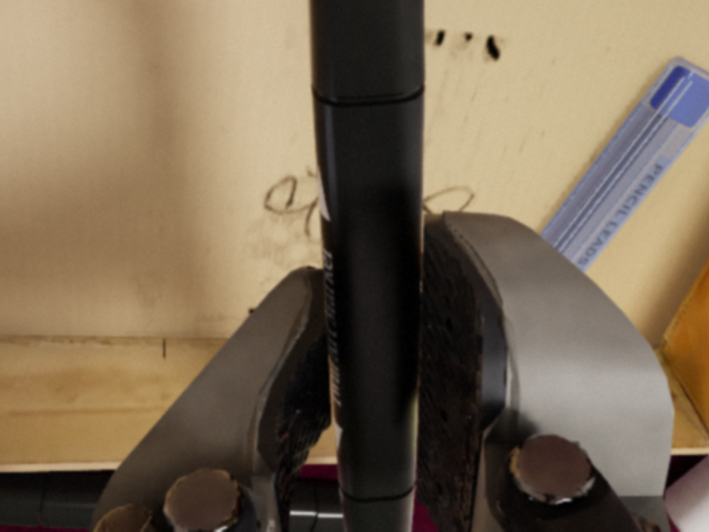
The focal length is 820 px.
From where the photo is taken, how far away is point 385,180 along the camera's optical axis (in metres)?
0.109

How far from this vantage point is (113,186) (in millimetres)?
186

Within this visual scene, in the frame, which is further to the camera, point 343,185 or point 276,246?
point 276,246

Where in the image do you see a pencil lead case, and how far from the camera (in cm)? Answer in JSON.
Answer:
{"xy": [624, 176], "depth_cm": 20.0}

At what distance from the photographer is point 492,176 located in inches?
7.99

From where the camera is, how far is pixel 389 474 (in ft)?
0.483

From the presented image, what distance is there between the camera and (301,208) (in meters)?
0.199

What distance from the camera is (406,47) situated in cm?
9.8

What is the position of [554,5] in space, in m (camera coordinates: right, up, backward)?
(0.043, 0.056, -0.178)

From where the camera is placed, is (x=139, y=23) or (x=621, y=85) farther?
(x=621, y=85)

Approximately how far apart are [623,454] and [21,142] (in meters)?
0.142

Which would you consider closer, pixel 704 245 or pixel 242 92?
pixel 242 92

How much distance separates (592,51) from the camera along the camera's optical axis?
0.612 ft

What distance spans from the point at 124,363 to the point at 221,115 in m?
0.071

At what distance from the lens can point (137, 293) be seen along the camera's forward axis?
0.206 meters

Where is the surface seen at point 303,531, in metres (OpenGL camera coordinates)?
(-0.016, -0.084, -0.259)
